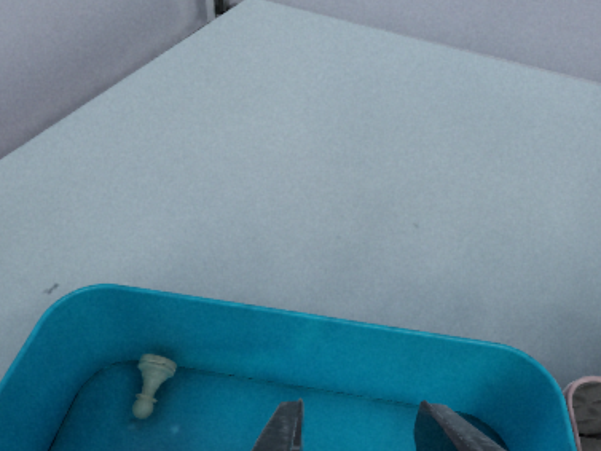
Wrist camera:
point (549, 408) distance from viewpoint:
18 centimeters
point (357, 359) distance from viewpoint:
21 centimeters
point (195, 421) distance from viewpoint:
22 centimeters
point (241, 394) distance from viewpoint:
23 centimeters
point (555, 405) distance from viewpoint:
18 centimeters
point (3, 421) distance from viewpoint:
17 centimeters
